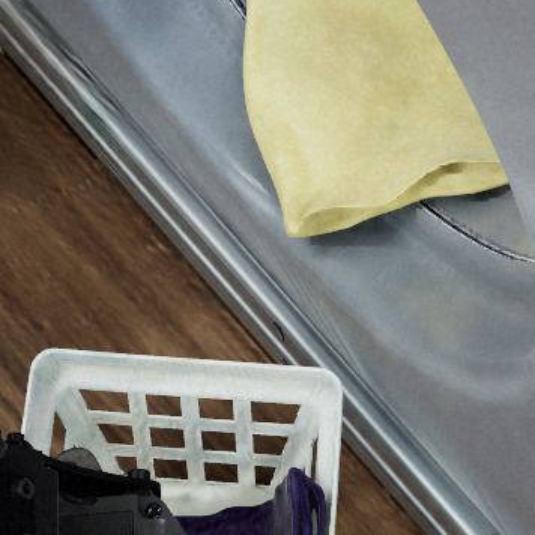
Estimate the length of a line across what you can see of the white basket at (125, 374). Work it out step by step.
Actual size ≈ 9.9 cm
Edges: (22, 427), (339, 452)
Size in pixels = √((339 - 22)² + (452 - 427)²) = 318 px
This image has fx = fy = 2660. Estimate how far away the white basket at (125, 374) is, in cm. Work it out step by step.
Distance = focal length · actual size / size in pixels = 2660 · 9.9 / 318 = 82.8 cm
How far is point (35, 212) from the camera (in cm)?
91.9
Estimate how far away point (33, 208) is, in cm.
91.9
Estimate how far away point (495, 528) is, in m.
0.825
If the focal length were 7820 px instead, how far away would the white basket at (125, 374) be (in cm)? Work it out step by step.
Distance = focal length · actual size / size in pixels = 7820 · 9.9 / 318 = 243.5 cm
